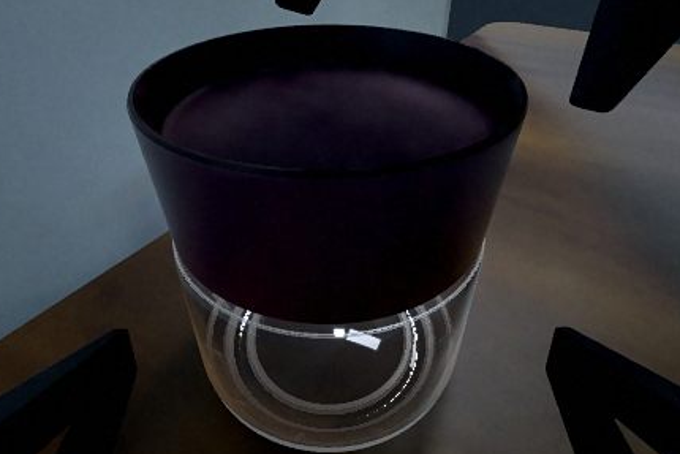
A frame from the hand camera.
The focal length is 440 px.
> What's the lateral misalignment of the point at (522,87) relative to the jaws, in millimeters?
right: 41 mm
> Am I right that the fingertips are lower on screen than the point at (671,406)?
nope
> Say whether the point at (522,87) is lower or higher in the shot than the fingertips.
higher
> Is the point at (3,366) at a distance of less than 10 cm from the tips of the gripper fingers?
nope
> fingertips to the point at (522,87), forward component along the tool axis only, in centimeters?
around 1.9 cm
